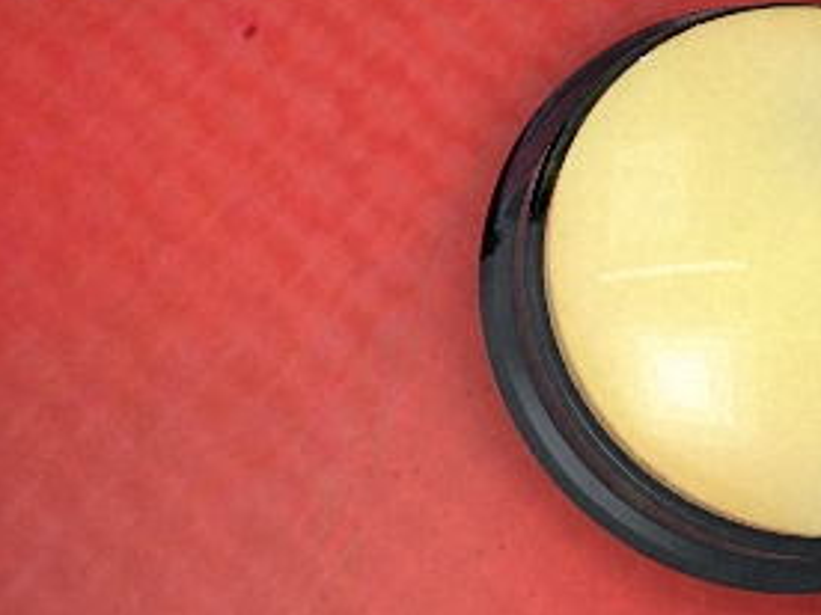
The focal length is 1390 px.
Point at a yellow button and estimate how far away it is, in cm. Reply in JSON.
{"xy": [706, 325], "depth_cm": 17.4}
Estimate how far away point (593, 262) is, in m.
0.180
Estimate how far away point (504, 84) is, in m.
0.224
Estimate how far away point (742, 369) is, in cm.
17.3
